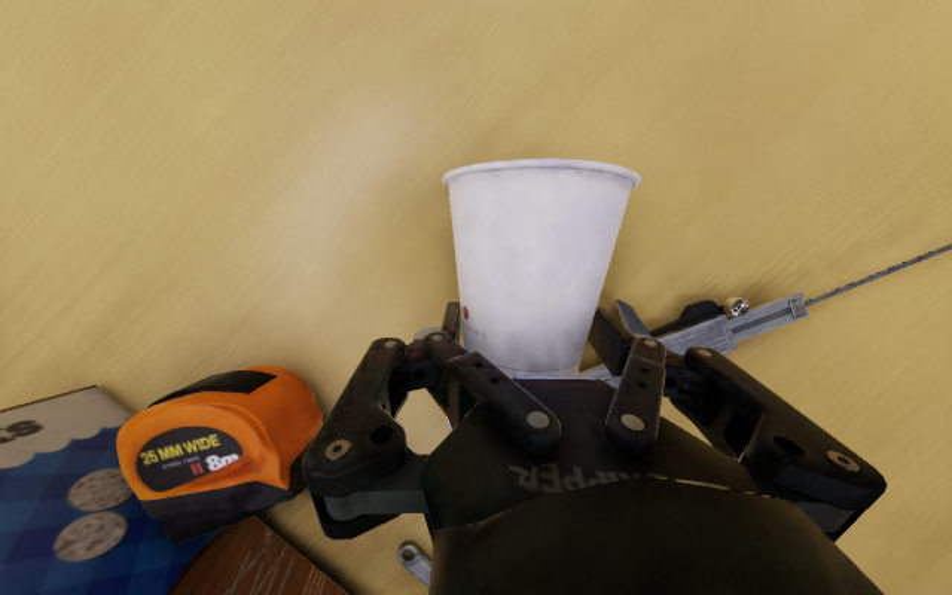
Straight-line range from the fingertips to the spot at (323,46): 20 cm.
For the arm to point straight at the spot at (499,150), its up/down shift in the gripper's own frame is 9 cm up.
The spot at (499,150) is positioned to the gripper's left.
